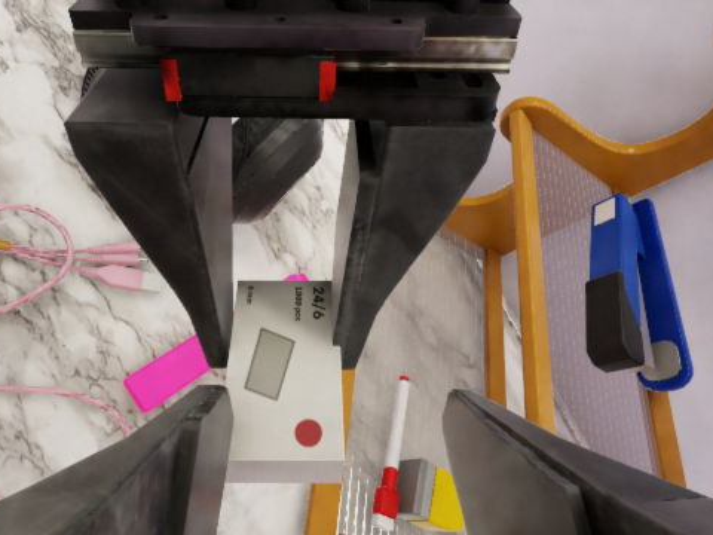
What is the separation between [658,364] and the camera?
36.4 centimetres

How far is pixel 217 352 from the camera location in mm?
142

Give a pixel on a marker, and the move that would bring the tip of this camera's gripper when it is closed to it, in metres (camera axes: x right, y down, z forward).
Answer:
(400, 403), offset (0.038, 0.079, 0.289)

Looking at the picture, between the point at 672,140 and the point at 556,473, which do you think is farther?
the point at 672,140

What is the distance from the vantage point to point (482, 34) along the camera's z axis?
0.317 ft

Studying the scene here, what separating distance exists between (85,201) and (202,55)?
0.295 meters

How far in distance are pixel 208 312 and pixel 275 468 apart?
1.64 inches

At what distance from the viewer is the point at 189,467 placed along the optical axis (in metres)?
0.087

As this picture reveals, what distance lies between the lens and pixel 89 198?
34.2 cm

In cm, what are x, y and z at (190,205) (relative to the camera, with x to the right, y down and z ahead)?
(-3.5, -1.3, 10.8)

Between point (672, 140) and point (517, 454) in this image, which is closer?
point (517, 454)

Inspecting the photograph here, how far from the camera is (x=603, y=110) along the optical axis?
19.17 inches

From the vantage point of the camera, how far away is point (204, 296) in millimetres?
127

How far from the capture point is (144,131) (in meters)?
0.096

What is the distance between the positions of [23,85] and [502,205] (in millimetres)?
403

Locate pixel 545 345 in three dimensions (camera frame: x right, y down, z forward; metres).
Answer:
(0.110, 0.046, 0.317)

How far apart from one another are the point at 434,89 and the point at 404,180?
18mm

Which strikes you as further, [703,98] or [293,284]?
[703,98]
